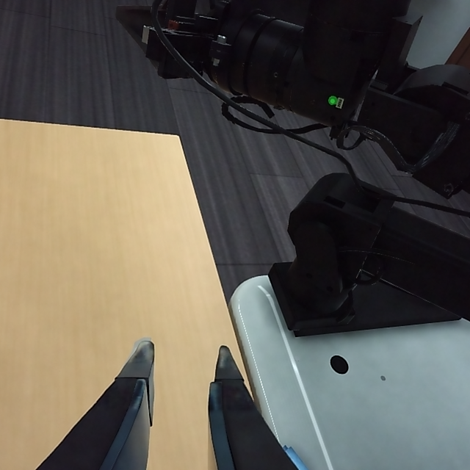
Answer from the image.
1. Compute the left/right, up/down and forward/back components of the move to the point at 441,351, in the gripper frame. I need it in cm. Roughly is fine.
right 24 cm / down 27 cm / forward 26 cm
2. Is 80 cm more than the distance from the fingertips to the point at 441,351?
yes
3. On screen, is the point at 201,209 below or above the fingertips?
above
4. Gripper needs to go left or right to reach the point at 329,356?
right
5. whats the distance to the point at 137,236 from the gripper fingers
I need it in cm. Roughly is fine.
36 cm
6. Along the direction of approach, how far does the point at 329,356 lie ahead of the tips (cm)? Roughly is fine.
23 cm
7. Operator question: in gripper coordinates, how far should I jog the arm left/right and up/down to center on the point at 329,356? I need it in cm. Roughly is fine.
right 11 cm / down 24 cm
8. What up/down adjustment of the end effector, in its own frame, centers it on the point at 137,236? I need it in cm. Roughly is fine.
down 15 cm
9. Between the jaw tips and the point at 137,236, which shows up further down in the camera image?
the jaw tips
